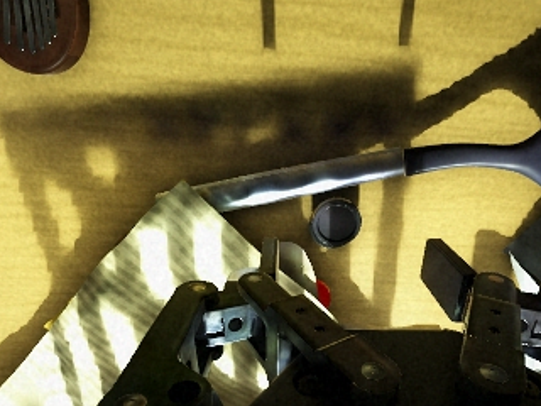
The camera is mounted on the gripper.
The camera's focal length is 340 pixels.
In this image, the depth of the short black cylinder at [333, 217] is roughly 0.223 metres.
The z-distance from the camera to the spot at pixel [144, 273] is 0.220 metres.
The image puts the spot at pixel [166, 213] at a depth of 0.209 metres.
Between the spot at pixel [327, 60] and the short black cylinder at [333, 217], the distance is 0.092 metres.
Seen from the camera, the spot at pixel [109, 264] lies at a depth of 0.219 metres.
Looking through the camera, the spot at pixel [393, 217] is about 0.234 metres away.
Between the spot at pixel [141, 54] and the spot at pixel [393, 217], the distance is 0.185 metres.
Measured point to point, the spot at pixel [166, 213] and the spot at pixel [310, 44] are 0.127 metres apart.
